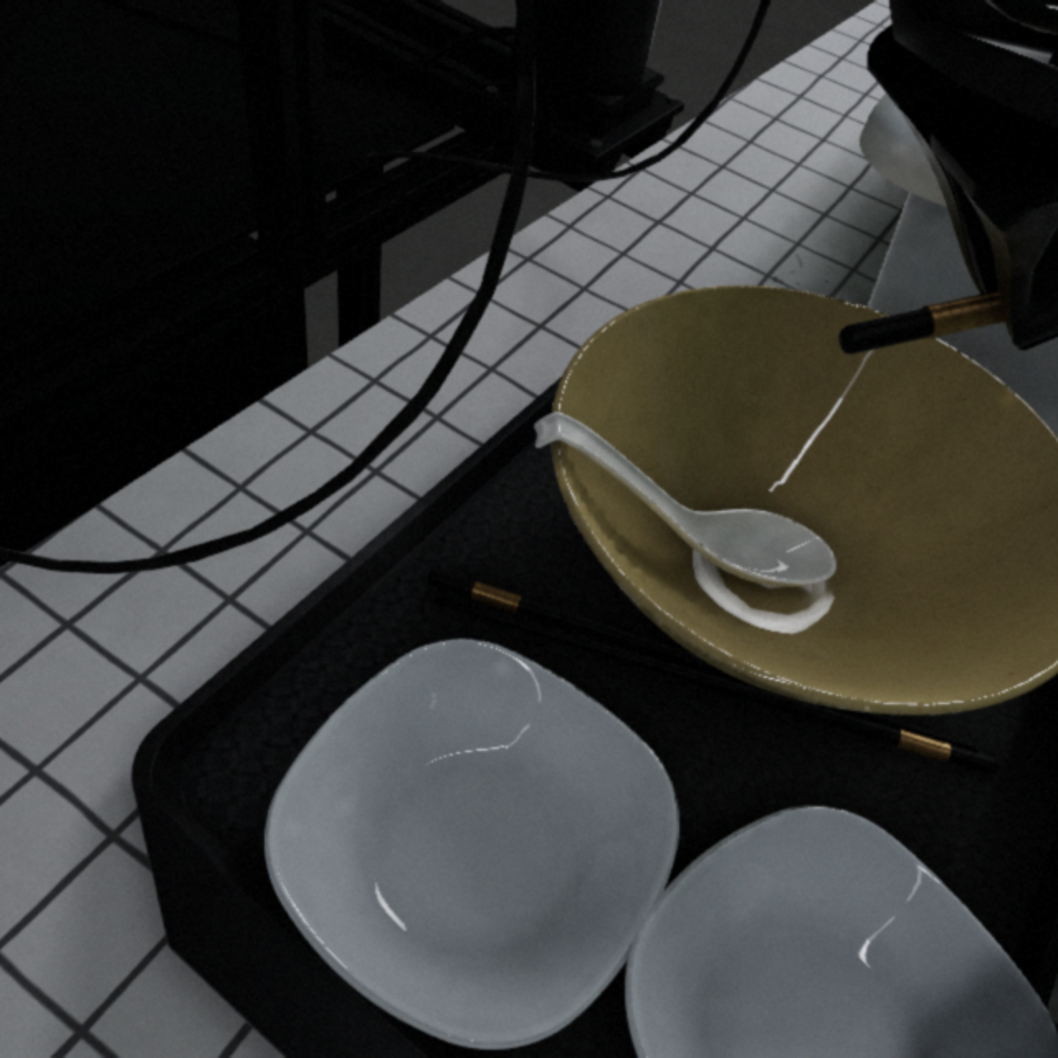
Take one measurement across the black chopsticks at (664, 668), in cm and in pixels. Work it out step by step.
Real size ≈ 23.5 cm
Edges: (435, 601), (998, 767)
Size in the image = sqrt((998 - 435)^2 + (767 - 601)^2) = 587 px
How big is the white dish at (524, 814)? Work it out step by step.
Real size ≈ 12.4 cm
Edges: (320, 729), (628, 959)
Size in the image = sqrt((628 - 320)^2 + (959 - 729)^2) = 384 px
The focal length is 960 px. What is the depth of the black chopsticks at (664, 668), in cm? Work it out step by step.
Depth = focal length * real size / size in the image = 960 * 23.5 / 587 = 38.4 cm
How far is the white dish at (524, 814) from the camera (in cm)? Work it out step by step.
Depth = focal length * real size / size in the image = 960 * 12.4 / 384 = 31.0 cm
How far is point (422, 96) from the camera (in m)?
0.746
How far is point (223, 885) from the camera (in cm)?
29.2
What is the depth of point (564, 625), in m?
0.398
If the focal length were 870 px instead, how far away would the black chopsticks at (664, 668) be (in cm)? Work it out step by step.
Depth = focal length * real size / size in the image = 870 * 23.5 / 587 = 34.8 cm
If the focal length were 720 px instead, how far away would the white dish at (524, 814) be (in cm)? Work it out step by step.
Depth = focal length * real size / size in the image = 720 * 12.4 / 384 = 23.2 cm
